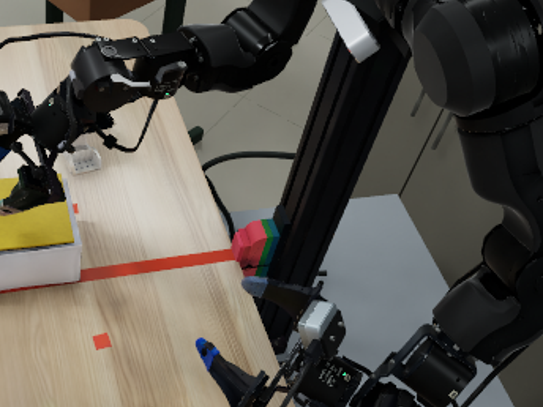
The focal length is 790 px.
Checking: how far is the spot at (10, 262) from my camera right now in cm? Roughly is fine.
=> The camera is separated from the spot at (10, 262) by 93 centimetres.
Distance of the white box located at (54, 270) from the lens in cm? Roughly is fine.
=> The white box located at (54, 270) lies at roughly 97 centimetres from the camera.
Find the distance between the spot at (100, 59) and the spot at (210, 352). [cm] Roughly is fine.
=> The vector from the spot at (100, 59) to the spot at (210, 352) has a length of 33 centimetres.
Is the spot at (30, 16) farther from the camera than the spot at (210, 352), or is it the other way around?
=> Out of the spot at (30, 16) and the spot at (210, 352), the one further from the camera is the spot at (30, 16).
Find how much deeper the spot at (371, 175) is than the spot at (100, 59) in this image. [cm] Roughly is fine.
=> Taking the spot at (100, 59) as the reference, the spot at (371, 175) is farther away by 115 centimetres.
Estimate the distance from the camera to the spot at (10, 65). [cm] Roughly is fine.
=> Measured from the camera, the spot at (10, 65) is 126 centimetres away.
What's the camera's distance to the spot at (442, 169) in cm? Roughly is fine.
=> Relative to the camera, the spot at (442, 169) sits at a depth of 170 centimetres.
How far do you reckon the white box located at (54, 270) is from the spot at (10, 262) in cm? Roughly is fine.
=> In the real scene, the white box located at (54, 270) and the spot at (10, 262) are separated by 6 centimetres, point to point.
